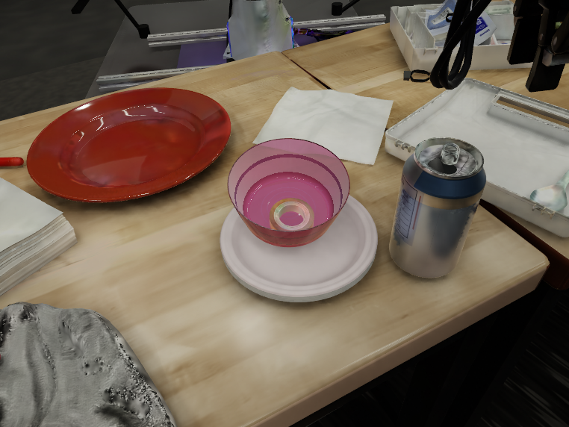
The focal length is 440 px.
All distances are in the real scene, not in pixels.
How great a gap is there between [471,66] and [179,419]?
67.1cm

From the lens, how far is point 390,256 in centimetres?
43.5

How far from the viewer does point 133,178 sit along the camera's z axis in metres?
0.541

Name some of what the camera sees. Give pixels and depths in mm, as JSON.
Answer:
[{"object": "red plate", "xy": [145, 145], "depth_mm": 588}, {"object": "pink bowl", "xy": [252, 190], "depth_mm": 473}, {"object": "soda can", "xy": [428, 187], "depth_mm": 341}]

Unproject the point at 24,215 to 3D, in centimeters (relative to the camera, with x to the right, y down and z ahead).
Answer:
(-26.8, 0.2, 44.8)

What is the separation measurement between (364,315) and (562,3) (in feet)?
0.902

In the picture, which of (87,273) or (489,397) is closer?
(87,273)

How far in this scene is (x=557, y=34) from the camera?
0.940 feet

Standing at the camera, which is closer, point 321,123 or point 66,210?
point 66,210

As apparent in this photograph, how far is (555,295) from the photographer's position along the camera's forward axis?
0.505 metres

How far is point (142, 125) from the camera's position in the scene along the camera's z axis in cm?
63.0

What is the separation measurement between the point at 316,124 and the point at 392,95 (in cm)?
14.2

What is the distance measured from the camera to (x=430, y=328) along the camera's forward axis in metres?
0.378

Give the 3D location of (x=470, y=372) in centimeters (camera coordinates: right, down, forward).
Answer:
(28.3, 24.2, 66.2)

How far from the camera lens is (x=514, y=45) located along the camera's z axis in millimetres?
356

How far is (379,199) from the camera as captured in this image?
19.58 inches

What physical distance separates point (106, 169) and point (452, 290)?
432 millimetres
